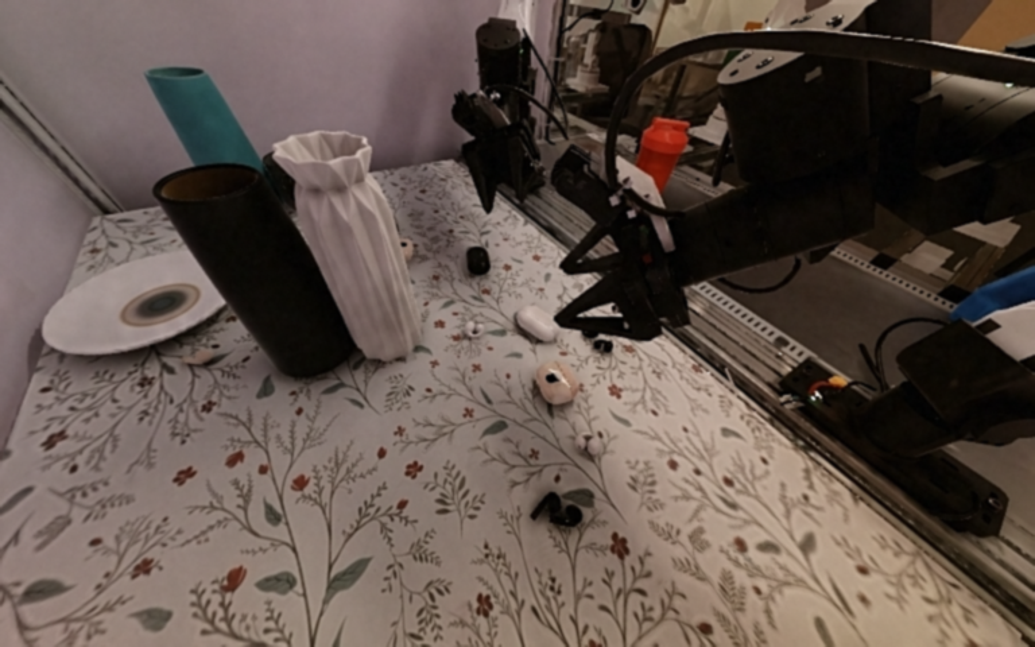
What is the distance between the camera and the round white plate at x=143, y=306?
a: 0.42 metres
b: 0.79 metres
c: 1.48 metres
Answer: a
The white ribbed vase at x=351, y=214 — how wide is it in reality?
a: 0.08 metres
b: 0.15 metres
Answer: a
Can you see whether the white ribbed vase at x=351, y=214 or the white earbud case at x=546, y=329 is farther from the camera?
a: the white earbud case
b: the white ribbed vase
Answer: a
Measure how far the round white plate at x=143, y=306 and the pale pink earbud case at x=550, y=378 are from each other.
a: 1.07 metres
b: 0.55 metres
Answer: b
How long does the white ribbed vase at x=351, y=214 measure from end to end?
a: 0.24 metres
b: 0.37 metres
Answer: a
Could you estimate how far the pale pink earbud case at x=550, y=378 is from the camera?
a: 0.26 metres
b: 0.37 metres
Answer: b
